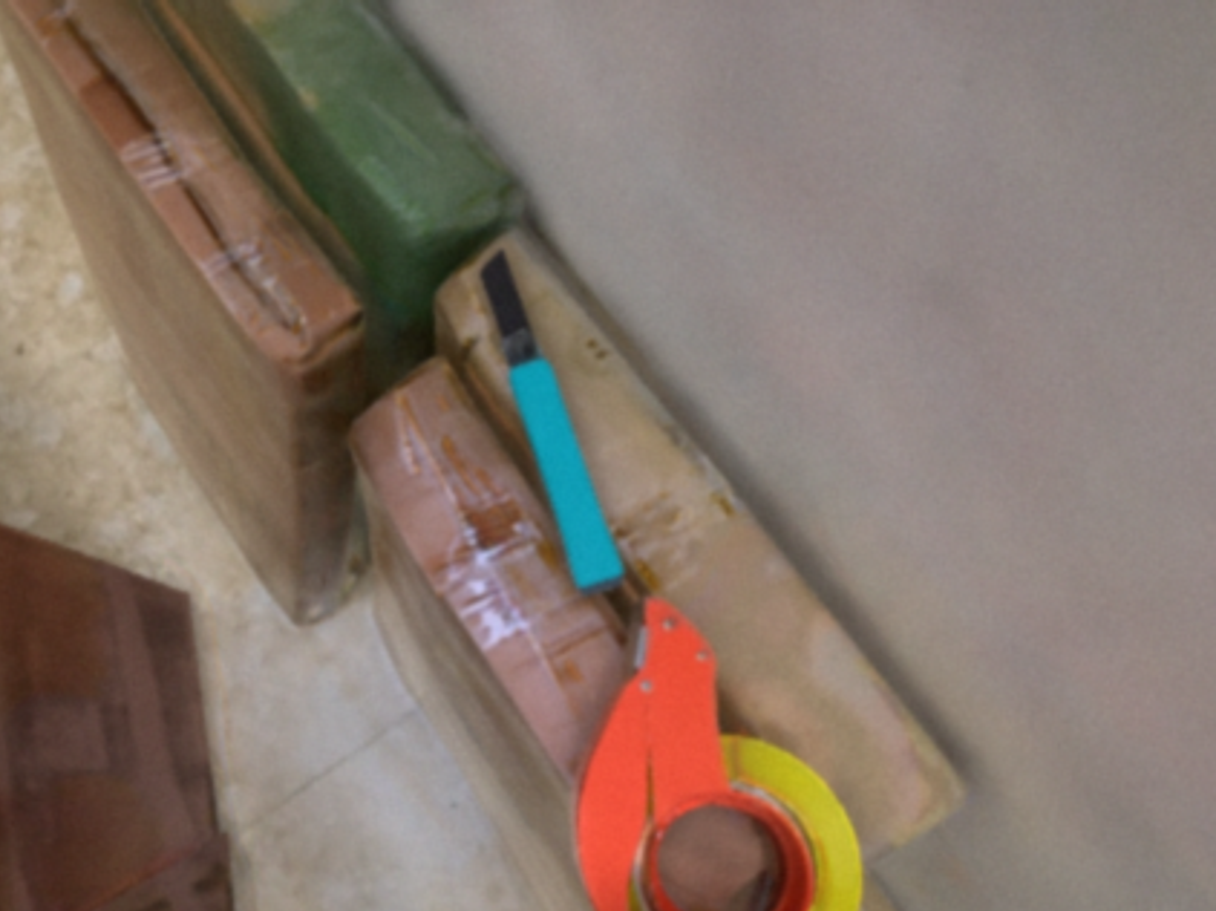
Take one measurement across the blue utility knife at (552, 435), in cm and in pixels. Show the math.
Actual size ≈ 20.7 cm
Endpoints: (492, 257), (604, 590)
Apparent size = √((604 − 492)² + (590 − 257)²) = 351 px
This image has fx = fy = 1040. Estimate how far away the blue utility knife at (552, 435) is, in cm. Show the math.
Distance from the camera = focal length × actual size ÷ apparent size = 1040 × 20.7 ÷ 351 = 61.3 cm
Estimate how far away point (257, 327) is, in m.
0.626
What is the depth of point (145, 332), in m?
0.959
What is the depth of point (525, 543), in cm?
58.8
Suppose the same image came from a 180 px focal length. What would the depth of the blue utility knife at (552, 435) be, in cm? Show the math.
Distance from the camera = focal length × actual size ÷ apparent size = 180 × 20.7 ÷ 351 = 10.6 cm
